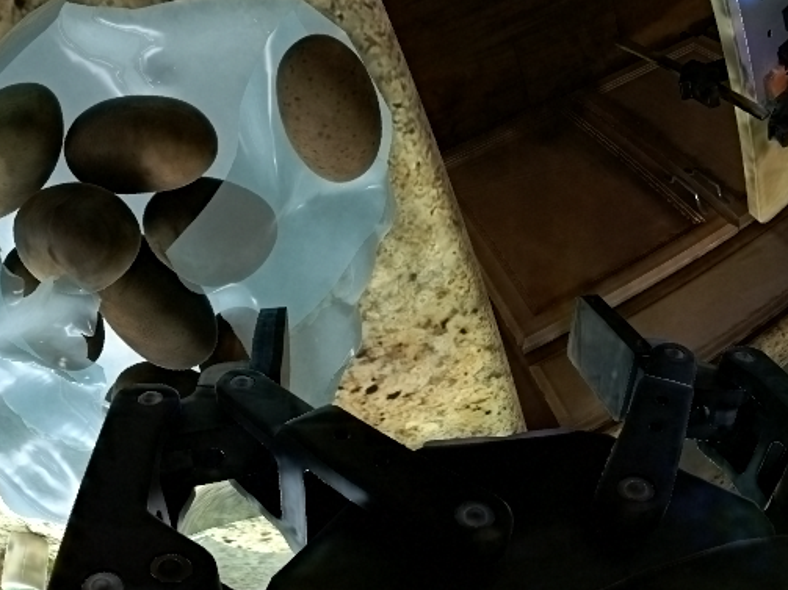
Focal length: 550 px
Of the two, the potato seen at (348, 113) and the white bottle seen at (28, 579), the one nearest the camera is the potato.
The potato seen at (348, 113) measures 4.4 centimeters across.
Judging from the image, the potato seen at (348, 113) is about 7.0 centimeters long.
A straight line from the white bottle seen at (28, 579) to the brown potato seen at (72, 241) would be 46.1 centimeters long.
